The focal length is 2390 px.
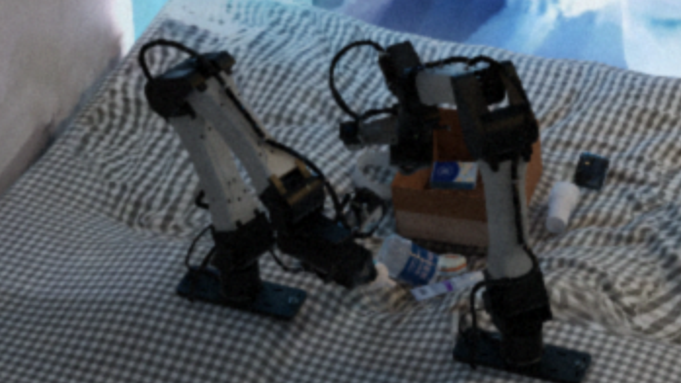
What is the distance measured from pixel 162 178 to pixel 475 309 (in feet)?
2.710

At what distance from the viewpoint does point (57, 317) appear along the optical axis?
3761mm

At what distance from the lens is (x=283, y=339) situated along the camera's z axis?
12.022 ft

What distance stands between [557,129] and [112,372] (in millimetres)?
959

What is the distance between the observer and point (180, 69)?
3.557 metres

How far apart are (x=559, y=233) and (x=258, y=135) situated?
664 mm

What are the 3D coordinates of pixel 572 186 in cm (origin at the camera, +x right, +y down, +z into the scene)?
(38.3, -0.8, 395.1)

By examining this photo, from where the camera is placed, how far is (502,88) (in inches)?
135.07

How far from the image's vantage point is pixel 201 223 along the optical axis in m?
3.999

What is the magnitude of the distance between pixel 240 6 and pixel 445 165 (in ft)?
2.172

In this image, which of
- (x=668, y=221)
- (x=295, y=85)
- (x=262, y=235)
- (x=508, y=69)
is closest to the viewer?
(x=508, y=69)

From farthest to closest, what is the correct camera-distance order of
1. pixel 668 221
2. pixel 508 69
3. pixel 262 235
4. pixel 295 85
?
pixel 295 85 > pixel 668 221 > pixel 262 235 > pixel 508 69

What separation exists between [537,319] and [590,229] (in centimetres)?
41.3

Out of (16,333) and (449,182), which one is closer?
(16,333)

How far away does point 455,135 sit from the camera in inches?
160.49

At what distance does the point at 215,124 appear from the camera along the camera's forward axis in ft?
11.519

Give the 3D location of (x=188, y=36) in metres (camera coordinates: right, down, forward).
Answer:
(-0.284, -0.290, 4.452)

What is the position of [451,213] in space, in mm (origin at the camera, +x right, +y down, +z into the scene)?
(181, 37, 3894)

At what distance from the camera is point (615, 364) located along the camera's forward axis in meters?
3.557

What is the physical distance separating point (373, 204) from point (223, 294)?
285mm

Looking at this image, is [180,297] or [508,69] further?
[180,297]

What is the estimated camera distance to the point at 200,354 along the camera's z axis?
364.5 centimetres

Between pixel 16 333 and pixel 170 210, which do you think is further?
pixel 170 210
